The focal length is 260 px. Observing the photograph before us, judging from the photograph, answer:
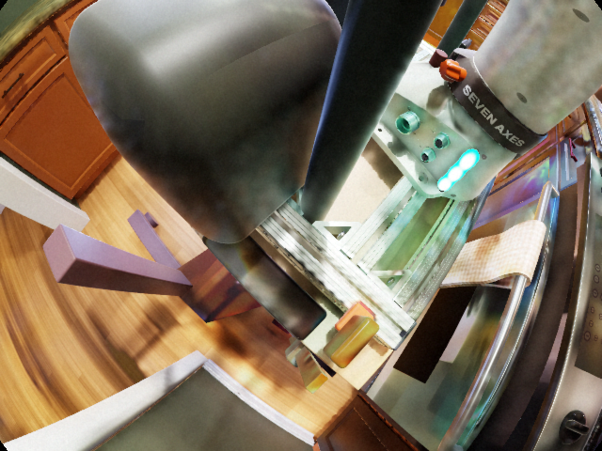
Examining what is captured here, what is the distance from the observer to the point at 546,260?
0.385 m

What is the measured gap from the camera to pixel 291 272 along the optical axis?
0.278 metres

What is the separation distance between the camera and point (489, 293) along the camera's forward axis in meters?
0.511

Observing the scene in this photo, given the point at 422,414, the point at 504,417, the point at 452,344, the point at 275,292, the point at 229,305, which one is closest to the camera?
the point at 275,292

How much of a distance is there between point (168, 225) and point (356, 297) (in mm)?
1046

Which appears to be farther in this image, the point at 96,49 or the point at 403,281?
the point at 403,281

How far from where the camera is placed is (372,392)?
686 millimetres

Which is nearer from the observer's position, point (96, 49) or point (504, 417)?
point (96, 49)

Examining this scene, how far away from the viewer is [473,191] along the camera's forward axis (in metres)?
0.267

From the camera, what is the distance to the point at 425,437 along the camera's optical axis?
0.358 meters

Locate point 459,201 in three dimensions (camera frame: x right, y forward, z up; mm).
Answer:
(204, 284, 31)

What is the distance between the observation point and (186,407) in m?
0.516

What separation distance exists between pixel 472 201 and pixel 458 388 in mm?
400

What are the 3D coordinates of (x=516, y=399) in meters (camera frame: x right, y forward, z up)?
(0.386, 0.260, -0.312)

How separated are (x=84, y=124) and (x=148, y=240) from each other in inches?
23.79

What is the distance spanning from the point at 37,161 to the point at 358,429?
61.88 inches

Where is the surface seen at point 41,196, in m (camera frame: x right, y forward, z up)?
(-1.076, 0.662, 0.119)

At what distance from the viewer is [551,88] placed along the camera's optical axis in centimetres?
10.8

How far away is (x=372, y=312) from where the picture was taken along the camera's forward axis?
0.773 ft

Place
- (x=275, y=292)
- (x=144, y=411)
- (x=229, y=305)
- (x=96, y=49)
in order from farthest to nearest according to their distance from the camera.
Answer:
(x=229, y=305), (x=144, y=411), (x=275, y=292), (x=96, y=49)

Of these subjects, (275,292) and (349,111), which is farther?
(275,292)

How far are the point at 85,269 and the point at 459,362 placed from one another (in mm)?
766

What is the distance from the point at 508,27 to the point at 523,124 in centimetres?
8.8
